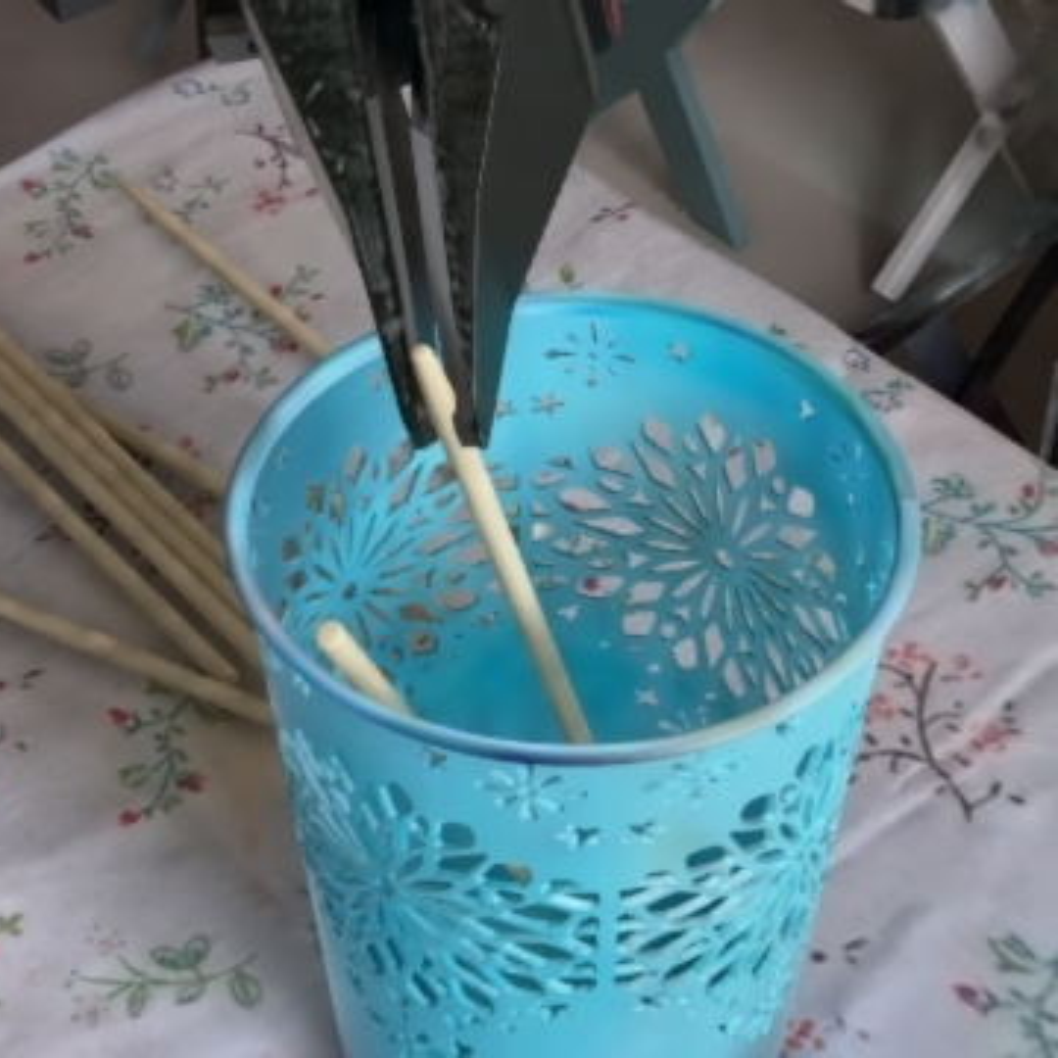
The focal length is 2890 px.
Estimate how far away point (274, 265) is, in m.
0.85
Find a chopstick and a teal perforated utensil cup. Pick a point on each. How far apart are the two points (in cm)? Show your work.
Chopstick: pixel (477, 495), depth ≈ 52.8 cm
Teal perforated utensil cup: pixel (674, 850), depth ≈ 53.1 cm
Difference across the image ≈ 7.5 cm
Depth difference = 53.1 − 52.8 = 0.3 cm
Distance = √(difference across the image² + depth difference²) = √(7.5² + 0.3²) = 7.5 cm
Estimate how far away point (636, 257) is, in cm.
83.8
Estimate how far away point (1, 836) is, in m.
0.71
